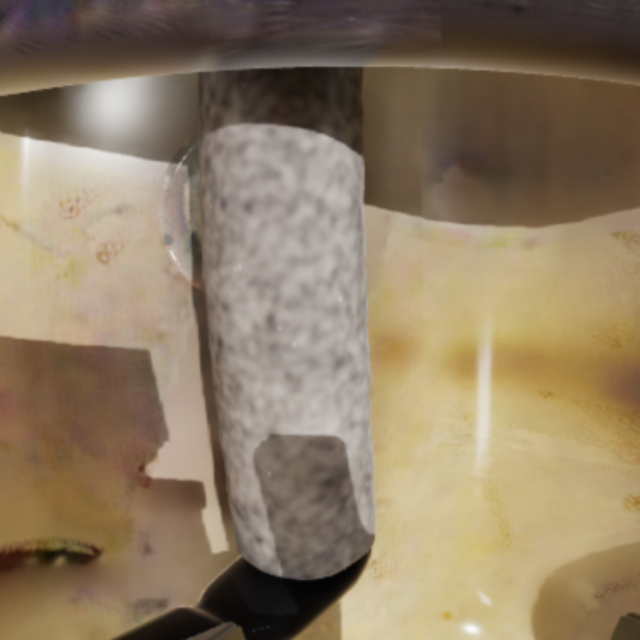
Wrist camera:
Input: pixel column 272, row 327 further from lens than pixel column 45, row 478
Output: No
Input: Is it the case that pixel column 420, row 125 lies farther from the camera than pixel column 548, row 72?
Output: Yes
Input: Guess how far pixel column 82, row 548 is from the lens. Answer in m. A rough figure will do.
Output: About 0.20 m
Input: From the camera's point of view, is pixel column 12, row 423 more than 0.4 m away?
Output: No
